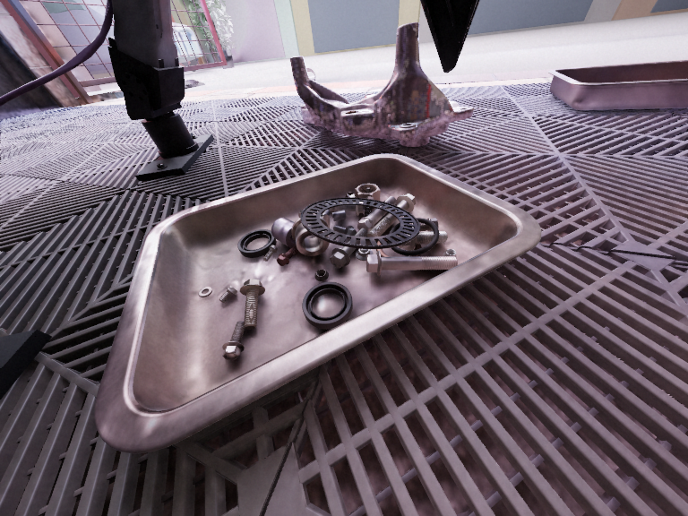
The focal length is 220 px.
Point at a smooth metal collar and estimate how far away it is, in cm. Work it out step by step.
Pixel: (281, 227)
Endpoints: (281, 217), (284, 244)
Span in pixels = √((284 − 281)² + (244 − 217)²) = 27 px
Physical span ≈ 2.5 cm
Depth = focal length × physical span ÷ span in pixels = 220 × 2.5 ÷ 27 = 20.4 cm
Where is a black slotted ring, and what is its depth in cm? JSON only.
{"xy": [322, 202], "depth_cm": 19.9}
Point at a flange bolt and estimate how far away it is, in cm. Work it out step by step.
Pixel: (249, 286)
Endpoints: (252, 278), (252, 328)
Span in pixels = 328 − 278 = 50 px
Physical span ≈ 3.5 cm
Depth = focal length × physical span ÷ span in pixels = 220 × 3.5 ÷ 50 = 15.4 cm
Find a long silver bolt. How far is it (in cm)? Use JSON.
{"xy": [372, 265], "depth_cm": 15.6}
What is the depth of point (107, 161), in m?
0.46
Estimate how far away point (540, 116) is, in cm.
40.3
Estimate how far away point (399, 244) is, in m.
0.14
